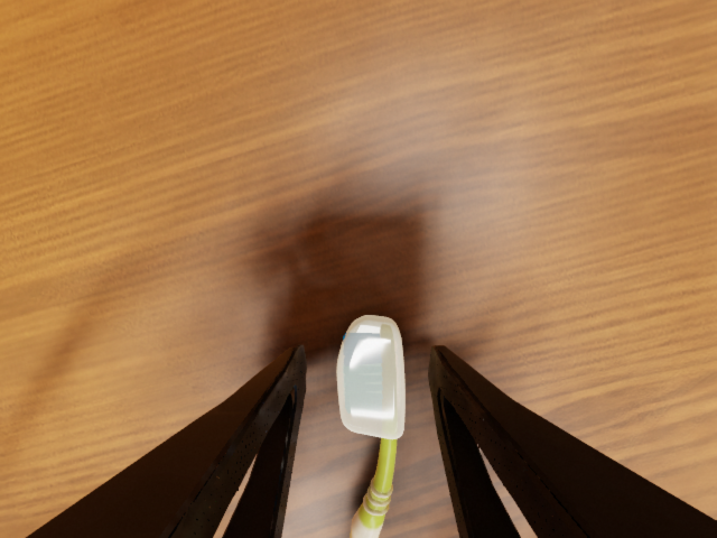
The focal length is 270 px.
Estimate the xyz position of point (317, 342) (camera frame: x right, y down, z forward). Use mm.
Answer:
(-15, 28, 102)

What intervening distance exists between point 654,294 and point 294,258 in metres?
0.131

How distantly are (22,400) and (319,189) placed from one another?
14.4cm

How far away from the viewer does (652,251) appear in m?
0.096

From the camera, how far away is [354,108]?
3.77 inches

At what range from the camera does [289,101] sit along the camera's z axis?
0.096 m

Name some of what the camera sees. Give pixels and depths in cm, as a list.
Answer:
- translucent cap (365, 369): 8.3 cm

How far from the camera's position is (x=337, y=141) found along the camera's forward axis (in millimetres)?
97

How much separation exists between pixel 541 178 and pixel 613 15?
0.058 m

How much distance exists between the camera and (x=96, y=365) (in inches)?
4.16

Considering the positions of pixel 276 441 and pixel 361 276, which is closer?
pixel 276 441

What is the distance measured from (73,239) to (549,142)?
177 mm

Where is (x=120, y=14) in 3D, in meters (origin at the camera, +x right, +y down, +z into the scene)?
(-0.084, -0.090, 0.096)

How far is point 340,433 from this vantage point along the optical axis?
0.105 metres

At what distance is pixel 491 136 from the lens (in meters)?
0.095

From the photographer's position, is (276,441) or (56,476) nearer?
(276,441)

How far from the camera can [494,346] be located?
0.330ft

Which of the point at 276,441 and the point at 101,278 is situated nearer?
the point at 276,441
